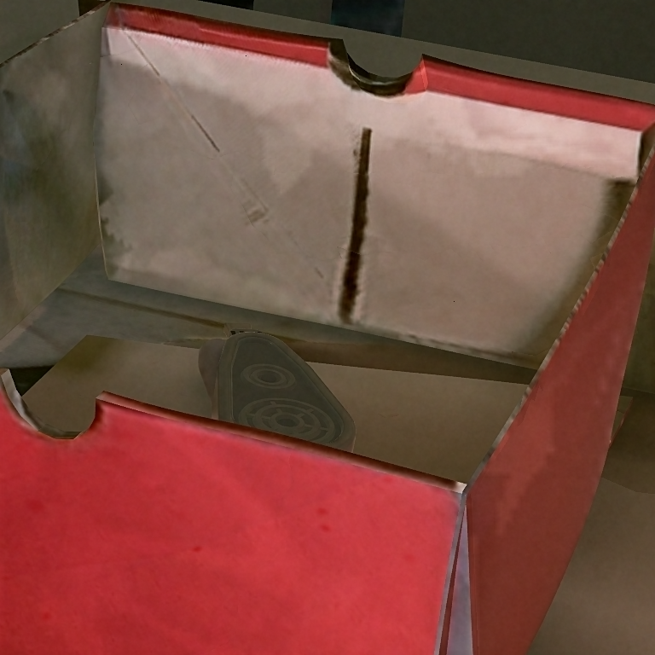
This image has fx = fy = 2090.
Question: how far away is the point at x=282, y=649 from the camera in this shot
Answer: roughly 50.3 centimetres

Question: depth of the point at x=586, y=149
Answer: roughly 70.1 centimetres

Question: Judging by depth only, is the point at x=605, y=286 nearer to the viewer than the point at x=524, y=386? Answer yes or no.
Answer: yes

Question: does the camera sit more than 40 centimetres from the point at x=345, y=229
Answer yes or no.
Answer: yes

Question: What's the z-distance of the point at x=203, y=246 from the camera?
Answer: roughly 76.1 centimetres

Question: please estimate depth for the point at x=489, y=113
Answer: roughly 70.7 centimetres

